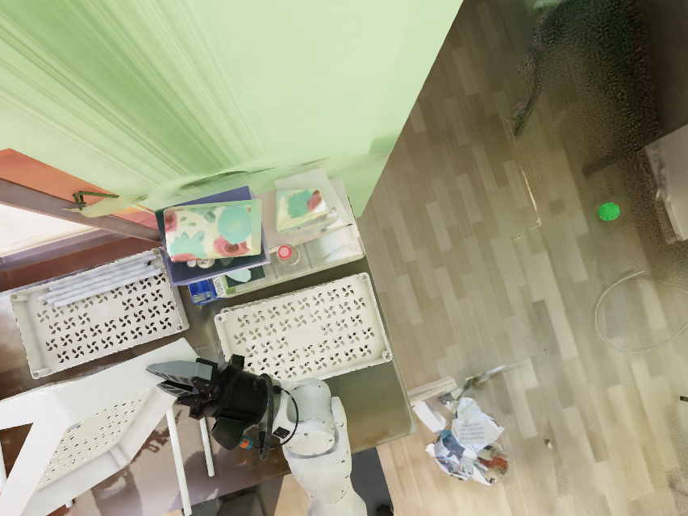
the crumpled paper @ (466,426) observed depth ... 169.2 centimetres.
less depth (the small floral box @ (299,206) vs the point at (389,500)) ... The small floral box @ (299,206).
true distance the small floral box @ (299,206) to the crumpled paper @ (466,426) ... 128.0 centimetres.
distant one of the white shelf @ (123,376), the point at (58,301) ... The point at (58,301).
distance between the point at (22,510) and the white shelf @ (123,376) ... 25.6 centimetres.
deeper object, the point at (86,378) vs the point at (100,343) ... The point at (100,343).
